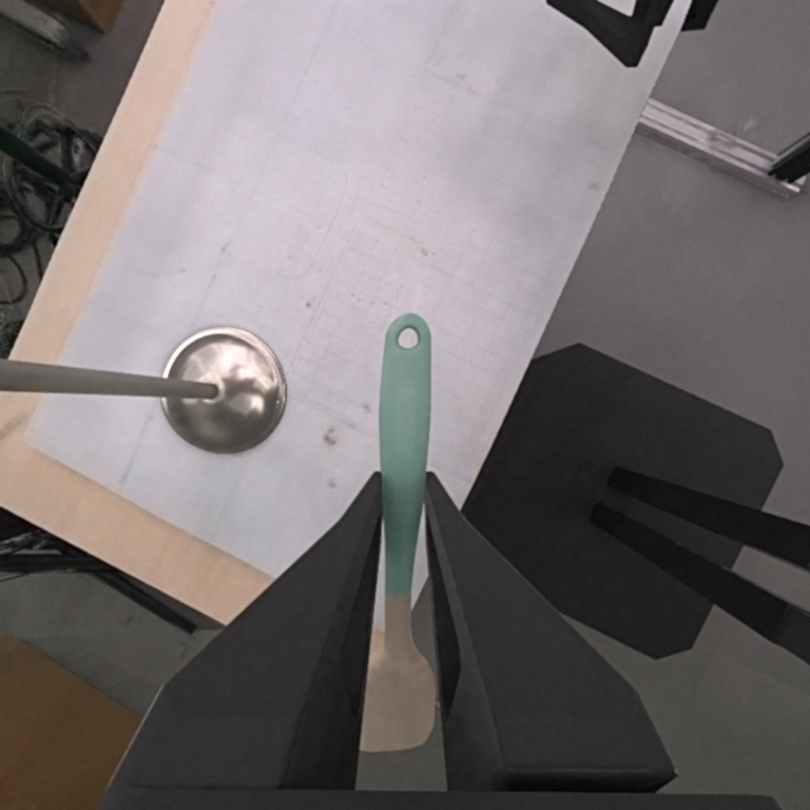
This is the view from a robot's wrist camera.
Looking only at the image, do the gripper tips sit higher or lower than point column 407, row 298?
lower
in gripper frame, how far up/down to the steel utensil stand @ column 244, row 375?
down 0.053 m
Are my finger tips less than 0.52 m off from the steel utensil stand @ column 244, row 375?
yes
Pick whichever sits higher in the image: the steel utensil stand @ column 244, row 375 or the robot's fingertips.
the steel utensil stand @ column 244, row 375
